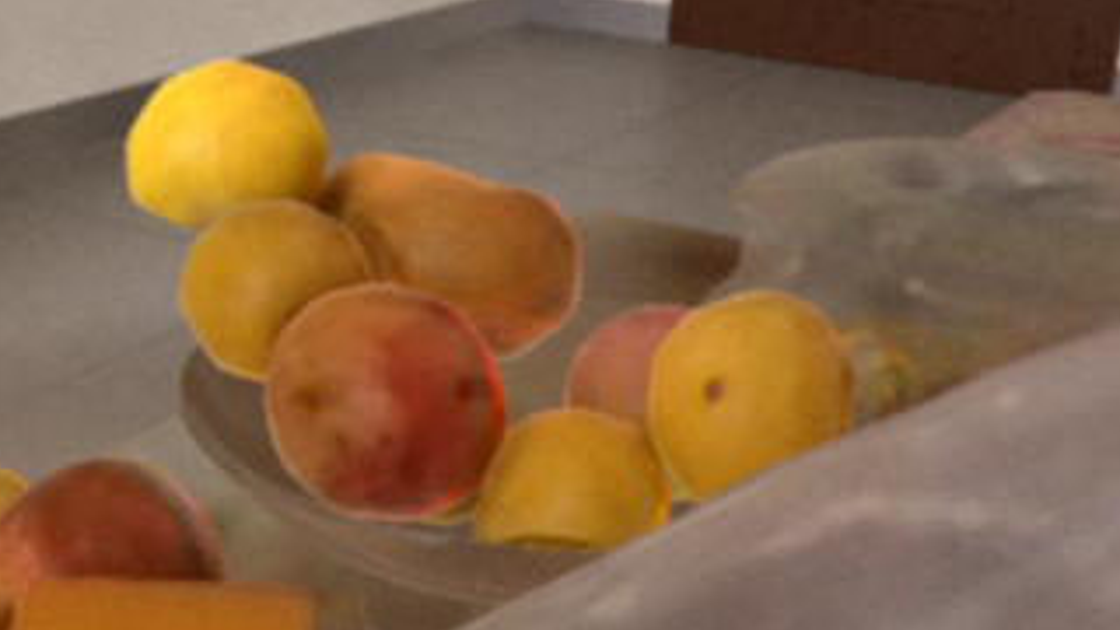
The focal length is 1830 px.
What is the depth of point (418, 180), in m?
0.787
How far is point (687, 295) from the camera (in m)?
1.171
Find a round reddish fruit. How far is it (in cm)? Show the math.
Pixel: (376, 421)
Edges: (266, 402), (503, 402)
Apparent size = 503 - 266 = 237 px
Actual size ~ 8.6 cm
Distance = focal length * actual size / apparent size = 1830 * 8.6 / 237 = 66.4 cm
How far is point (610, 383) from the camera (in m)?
0.707
